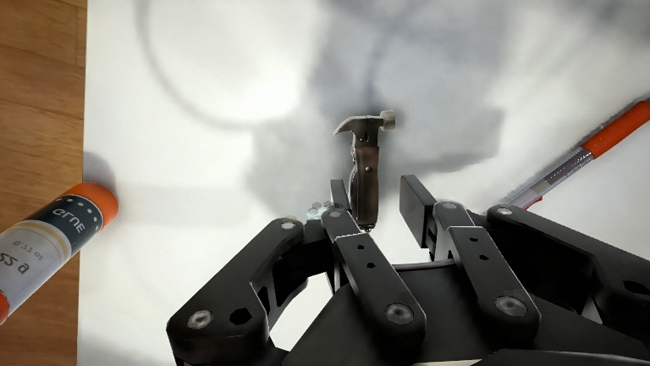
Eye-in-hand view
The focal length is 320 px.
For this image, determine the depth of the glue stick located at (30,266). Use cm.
12.9
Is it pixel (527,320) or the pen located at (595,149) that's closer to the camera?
pixel (527,320)
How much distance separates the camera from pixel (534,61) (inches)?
6.9
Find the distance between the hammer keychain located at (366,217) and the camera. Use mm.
190
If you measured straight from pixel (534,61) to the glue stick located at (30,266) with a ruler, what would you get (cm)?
25.4
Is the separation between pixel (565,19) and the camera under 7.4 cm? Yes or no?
No.
